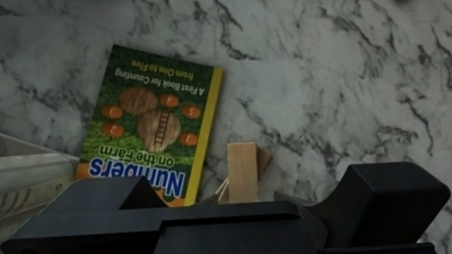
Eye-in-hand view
Seen from the wrist camera, point (290, 27) sits off the gripper axis vertically, at 5 in up.
In the gripper's forward direction, the gap from the tips to point (168, 88) measures 4 in.
To bring the jaws onto point (426, 56) vertically in the wrist view, the gripper should travel 4 in up.
